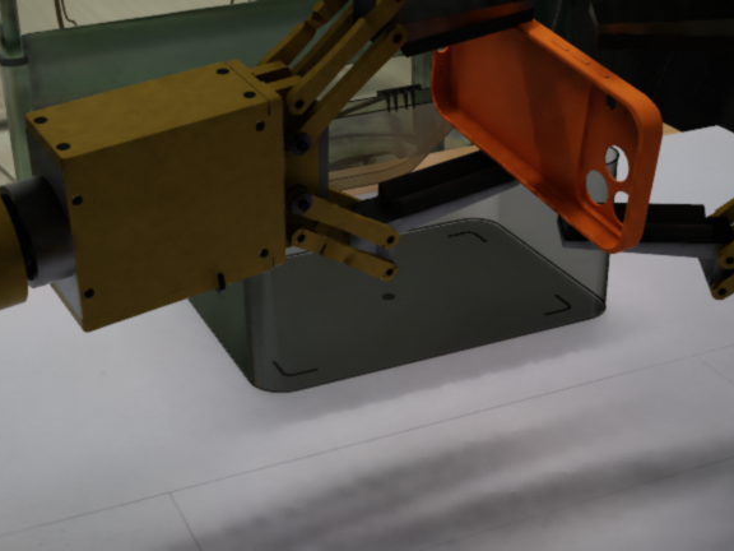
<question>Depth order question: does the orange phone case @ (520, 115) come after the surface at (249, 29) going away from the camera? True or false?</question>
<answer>false</answer>
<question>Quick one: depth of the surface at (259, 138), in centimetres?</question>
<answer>53.8</answer>
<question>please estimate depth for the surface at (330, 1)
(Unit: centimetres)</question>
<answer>56.3</answer>
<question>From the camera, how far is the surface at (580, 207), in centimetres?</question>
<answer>61.2</answer>
